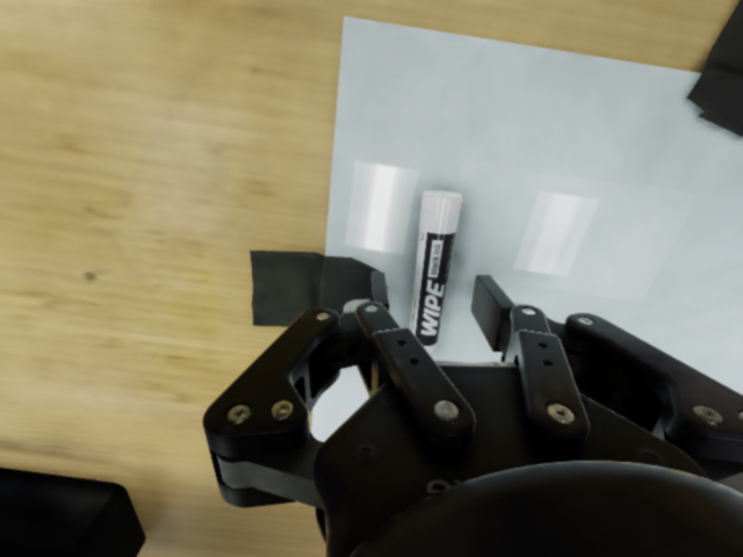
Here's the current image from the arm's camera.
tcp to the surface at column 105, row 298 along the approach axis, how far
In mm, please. Around 14 mm to go.
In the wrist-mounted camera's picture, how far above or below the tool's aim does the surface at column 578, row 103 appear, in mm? 87 mm up.
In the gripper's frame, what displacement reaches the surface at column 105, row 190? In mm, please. Move 167 mm to the left, 48 mm up and 14 mm forward.
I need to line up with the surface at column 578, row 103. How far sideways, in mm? Maybe 63 mm to the right.
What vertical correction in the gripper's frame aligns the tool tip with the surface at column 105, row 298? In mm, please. In the gripper frame, the vertical correction needed to align with the surface at column 105, row 298 is 14 mm down.
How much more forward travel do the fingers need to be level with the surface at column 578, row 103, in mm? 11 mm in the pointing direction.
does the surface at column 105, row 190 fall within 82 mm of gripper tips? No
